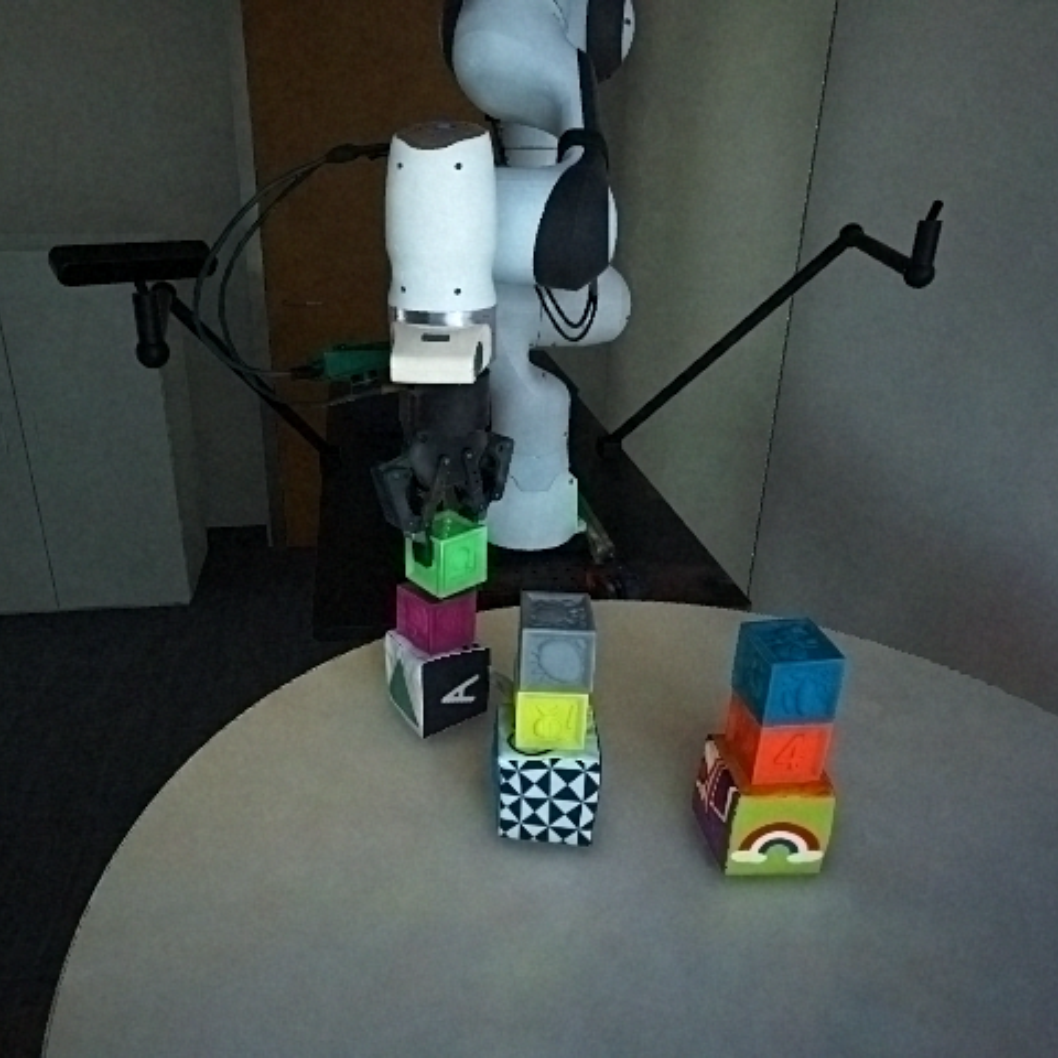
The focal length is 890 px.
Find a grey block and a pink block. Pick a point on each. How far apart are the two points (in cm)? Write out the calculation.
Grey block: pixel (547, 618), depth ~ 65.5 cm
Pink block: pixel (415, 602), depth ~ 80.8 cm
Gap across the image ~ 10.6 cm
Depth gap = 80.8 - 65.5 = 15.3 cm
Straight-line distance = sqrt(gap across the image**2 + depth gap**2) = sqrt(10.6**2 + 15.3**2) = 18.6 cm
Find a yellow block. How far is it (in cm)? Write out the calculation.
Position in the image: (543, 728)
Opposite edges: (513, 700), (587, 700)
Span in the image = 587 - 513 = 74 px
Actual span ~ 5.6 cm
Distance from the camera = focal length * actual span / span in the image = 890 * 5.6 / 74 = 67.4 cm
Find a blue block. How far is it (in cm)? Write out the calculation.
Position in the image: (785, 688)
Opposite edges: (732, 675), (843, 669)
Span in the image = sqrt((843 - 732)**2 + (675 - 669)**2) = 111 px
Actual span ~ 8.3 cm
Distance from the camera = focal length * actual span / span in the image = 890 * 8.3 / 111 = 66.5 cm
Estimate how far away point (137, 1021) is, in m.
0.56
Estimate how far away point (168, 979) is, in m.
0.59
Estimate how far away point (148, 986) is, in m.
0.59
